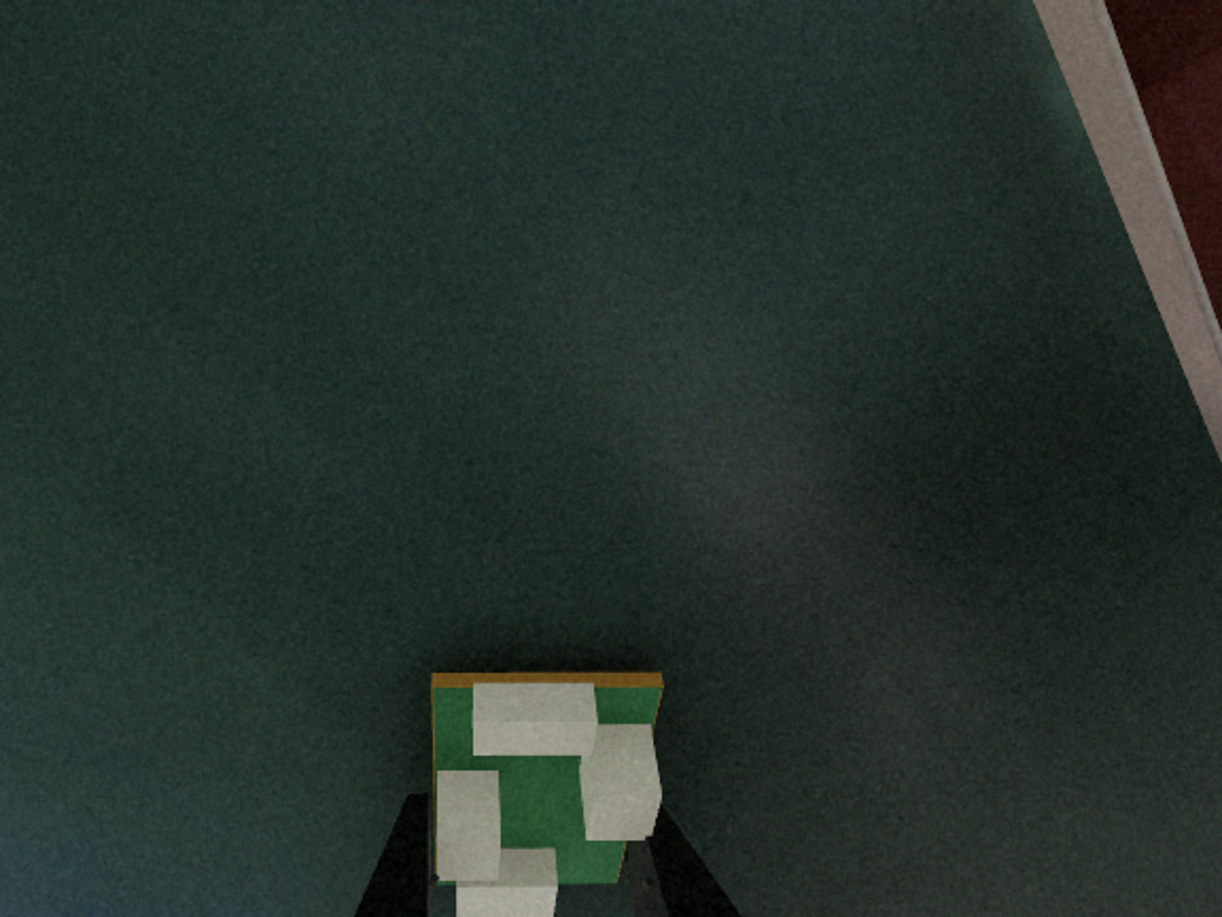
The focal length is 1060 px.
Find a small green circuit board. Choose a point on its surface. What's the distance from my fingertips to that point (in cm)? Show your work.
Where the fingertips would meet: at (533, 817), depth ≈ 8.4 cm
Small green circuit board: at (580, 773), depth ≈ 7.8 cm
Ahead = object depth − fingertip depth = 7.8 − 8.4 = -0.6 cm
Right of the fingertips ≈ 0.3 cm
Down from the fingertips ≈ -0.5 cm
Straight-line distance = √(ahead² + right² + down²) = √((-0.6)² + 0.3² + (-0.5)²) = 0.8 cm
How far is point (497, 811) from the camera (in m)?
0.076
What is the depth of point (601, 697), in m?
0.072
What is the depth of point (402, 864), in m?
0.070
